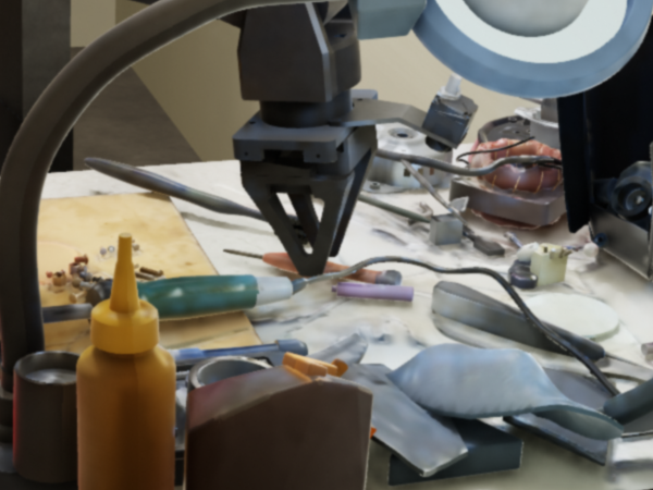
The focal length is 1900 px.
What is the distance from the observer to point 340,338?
1134 mm

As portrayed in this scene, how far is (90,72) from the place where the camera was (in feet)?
2.982

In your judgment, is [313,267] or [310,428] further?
[313,267]

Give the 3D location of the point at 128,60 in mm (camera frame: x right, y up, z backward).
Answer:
(-95, 88, -913)

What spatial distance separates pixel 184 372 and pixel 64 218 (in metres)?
0.256

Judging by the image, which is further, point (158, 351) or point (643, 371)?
point (643, 371)

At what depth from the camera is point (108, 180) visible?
134.1 centimetres

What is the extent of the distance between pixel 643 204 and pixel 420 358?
265mm

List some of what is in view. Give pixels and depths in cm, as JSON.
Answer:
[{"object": "amber squeeze bottle", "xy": [134, 477], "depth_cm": 87.9}, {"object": "motor stator", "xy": [507, 194], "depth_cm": 128.6}]

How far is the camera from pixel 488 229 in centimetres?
130.1

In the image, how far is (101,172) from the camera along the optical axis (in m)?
1.311

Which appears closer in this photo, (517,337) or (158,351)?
(158,351)

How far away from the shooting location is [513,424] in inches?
40.55

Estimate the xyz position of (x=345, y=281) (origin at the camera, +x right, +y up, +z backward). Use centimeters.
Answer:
(1.2, -2.3, -120.8)

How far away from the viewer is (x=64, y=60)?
5.595ft

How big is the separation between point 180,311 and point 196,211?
20.6 centimetres

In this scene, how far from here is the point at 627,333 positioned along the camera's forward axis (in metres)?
1.163

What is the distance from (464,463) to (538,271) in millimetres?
256
